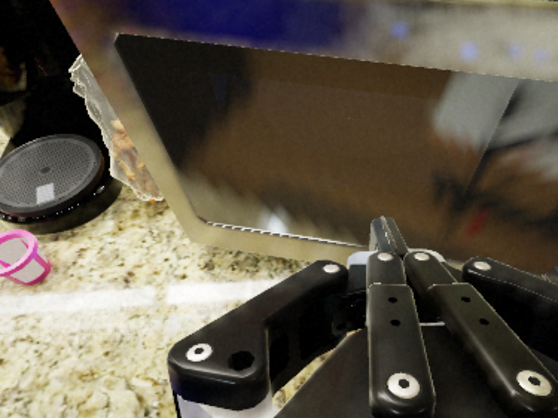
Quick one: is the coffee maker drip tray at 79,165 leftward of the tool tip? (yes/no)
Yes.
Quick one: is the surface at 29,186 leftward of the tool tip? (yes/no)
Yes.
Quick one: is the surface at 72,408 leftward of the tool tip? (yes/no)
Yes.
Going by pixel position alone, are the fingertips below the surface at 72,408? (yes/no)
No.
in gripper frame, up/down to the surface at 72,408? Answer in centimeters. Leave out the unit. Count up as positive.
-20.5
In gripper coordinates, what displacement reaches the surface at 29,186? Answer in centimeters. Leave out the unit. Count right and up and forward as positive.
(-35.4, -5.3, 25.5)
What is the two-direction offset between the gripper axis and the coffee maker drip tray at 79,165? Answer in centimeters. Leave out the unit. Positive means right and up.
(-31.0, -3.6)
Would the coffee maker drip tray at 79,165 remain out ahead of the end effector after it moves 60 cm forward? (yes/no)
No.
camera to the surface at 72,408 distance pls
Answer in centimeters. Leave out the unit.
32.2
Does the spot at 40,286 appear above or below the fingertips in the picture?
Below.
